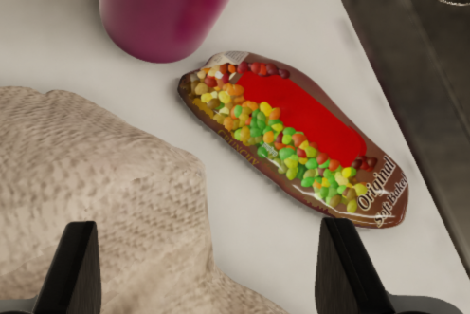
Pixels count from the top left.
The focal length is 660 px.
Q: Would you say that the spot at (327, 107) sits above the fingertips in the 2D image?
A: yes
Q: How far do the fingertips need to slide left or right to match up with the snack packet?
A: right 4.4 cm
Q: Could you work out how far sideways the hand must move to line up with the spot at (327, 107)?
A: right 6.3 cm
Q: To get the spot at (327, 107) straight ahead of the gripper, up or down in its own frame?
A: down
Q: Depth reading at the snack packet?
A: 32.2 cm
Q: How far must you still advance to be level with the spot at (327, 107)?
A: 19.1 cm
